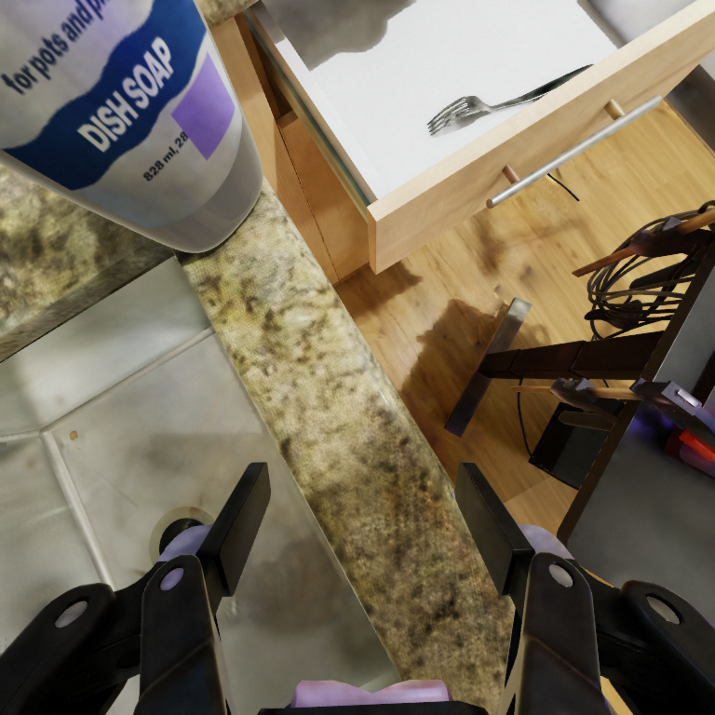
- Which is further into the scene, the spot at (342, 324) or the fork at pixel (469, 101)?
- the fork at pixel (469, 101)
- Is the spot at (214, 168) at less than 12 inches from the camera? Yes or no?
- Yes
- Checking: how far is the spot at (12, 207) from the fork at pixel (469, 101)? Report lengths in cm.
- It's about 48.6 centimeters.
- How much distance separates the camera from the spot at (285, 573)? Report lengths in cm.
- I'd estimate 31.0 centimeters.
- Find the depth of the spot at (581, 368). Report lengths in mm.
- 446 millimeters.
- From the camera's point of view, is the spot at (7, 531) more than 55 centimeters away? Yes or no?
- No
